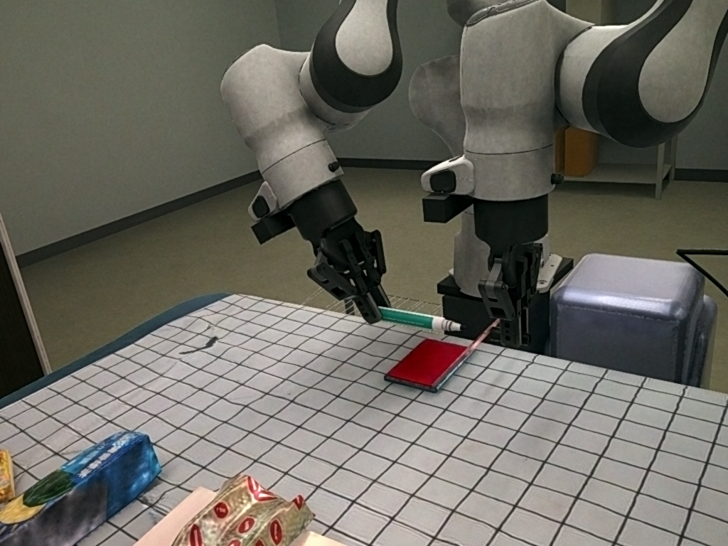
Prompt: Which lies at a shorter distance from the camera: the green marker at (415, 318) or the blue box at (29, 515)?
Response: The blue box

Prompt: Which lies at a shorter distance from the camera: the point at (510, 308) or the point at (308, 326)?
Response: The point at (510, 308)

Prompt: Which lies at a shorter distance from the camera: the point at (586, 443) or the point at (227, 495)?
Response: The point at (227, 495)

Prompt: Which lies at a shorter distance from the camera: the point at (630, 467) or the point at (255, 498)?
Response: The point at (255, 498)

